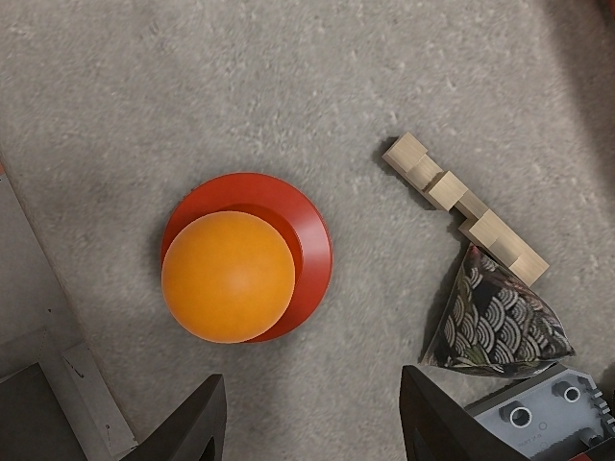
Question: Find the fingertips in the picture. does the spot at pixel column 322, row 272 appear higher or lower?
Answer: Higher

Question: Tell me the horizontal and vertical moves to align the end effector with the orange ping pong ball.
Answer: Left by 22 mm / up by 29 mm

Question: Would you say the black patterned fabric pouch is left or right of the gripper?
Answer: Right

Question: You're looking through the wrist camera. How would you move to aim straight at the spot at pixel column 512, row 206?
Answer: Right by 85 mm / up by 19 mm

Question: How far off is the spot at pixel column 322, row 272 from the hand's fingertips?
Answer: Approximately 65 mm

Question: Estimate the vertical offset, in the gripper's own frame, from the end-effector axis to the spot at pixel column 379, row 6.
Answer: Up by 96 mm

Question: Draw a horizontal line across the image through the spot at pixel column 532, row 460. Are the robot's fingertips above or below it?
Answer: Above

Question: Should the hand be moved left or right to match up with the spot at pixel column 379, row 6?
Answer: Right

